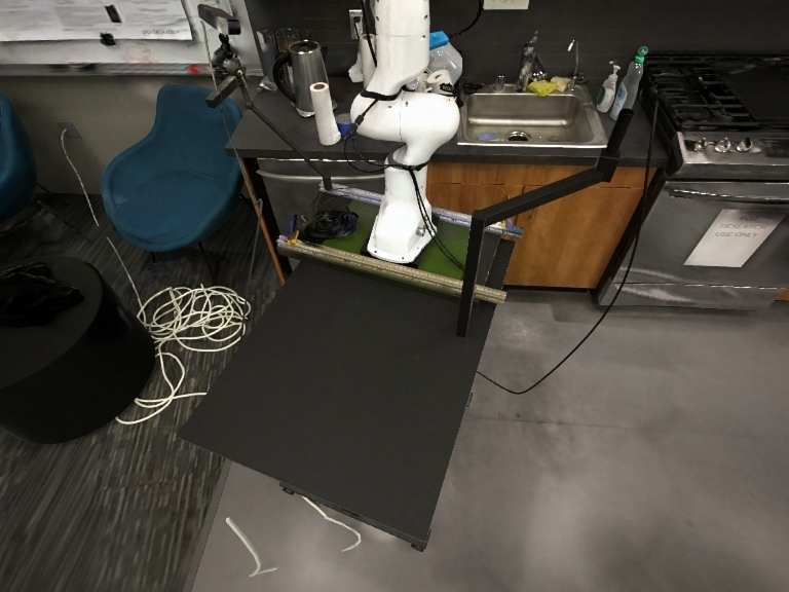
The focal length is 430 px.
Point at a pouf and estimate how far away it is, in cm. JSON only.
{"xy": [72, 361], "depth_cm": 160.4}
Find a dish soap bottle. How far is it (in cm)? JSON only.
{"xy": [629, 93], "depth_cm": 158.6}
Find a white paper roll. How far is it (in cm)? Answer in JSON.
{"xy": [318, 96], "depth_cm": 149.8}
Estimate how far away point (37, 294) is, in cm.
165.6
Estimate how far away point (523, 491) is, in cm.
165.5
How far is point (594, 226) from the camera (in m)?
1.817
